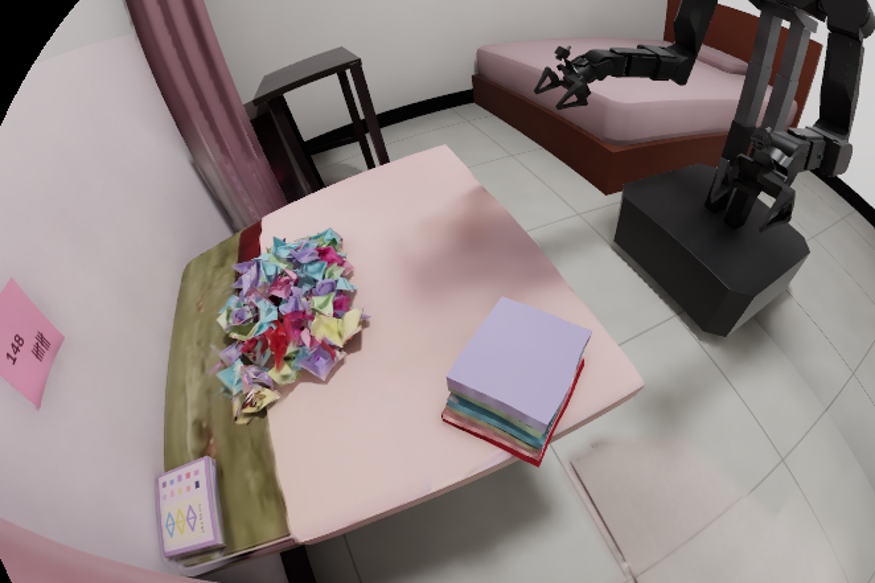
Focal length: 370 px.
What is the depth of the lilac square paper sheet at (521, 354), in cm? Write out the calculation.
Real size ≈ 13.2 cm
Edge pixels: (476, 333), (572, 378)
Size in the image = √((572 − 476)² + (378 − 333)²) = 106 px
Distance from the camera = focal length × real size / size in the image = 370 × 13.2 / 106 = 46.1 cm
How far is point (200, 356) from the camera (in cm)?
58.4
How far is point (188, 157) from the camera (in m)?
0.884
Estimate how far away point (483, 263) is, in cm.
64.0
